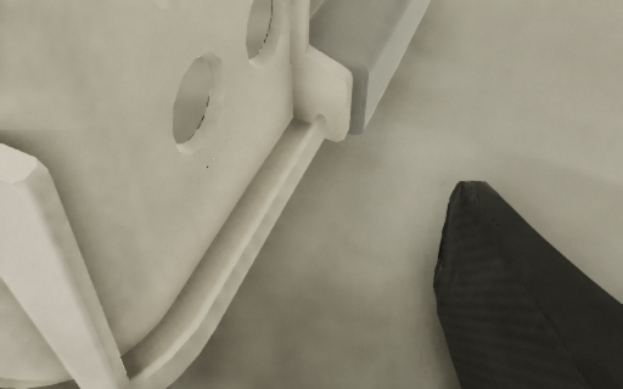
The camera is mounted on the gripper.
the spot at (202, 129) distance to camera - 0.059 m
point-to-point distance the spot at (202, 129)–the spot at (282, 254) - 0.056 m
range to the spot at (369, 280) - 0.109 m
